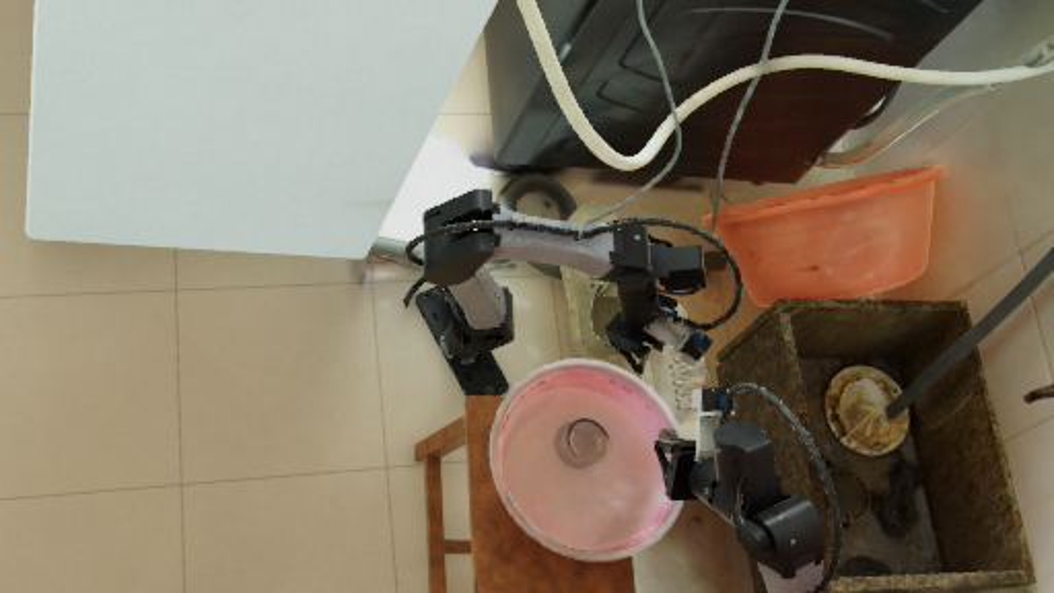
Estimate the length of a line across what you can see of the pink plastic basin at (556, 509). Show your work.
Actual span ≈ 27.3 cm
Edge pixels: (586, 358), (586, 562)
Span in the image = 562 - 358 = 204 px
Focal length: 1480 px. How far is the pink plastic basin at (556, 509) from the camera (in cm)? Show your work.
Distance from the camera = focal length · actual span / span in the image = 1480 · 27.3 / 204 = 198.1 cm
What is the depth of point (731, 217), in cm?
229.1
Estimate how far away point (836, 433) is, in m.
2.42
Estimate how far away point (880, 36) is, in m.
2.12
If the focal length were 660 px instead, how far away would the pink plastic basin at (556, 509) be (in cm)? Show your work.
Distance from the camera = focal length · actual span / span in the image = 660 · 27.3 / 204 = 88.3 cm
